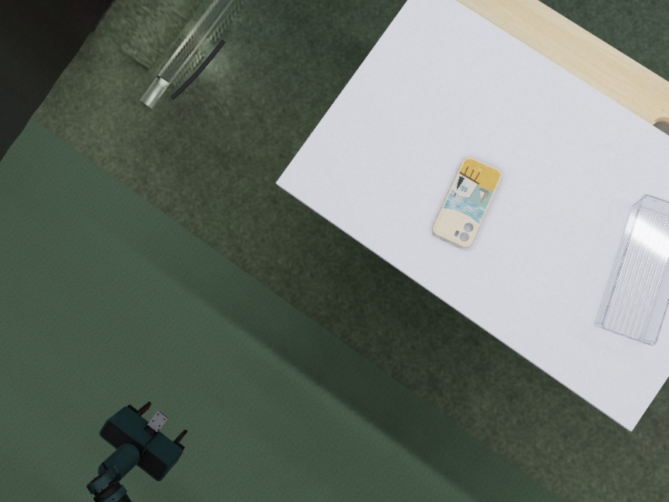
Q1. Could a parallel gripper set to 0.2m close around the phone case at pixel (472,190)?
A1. yes

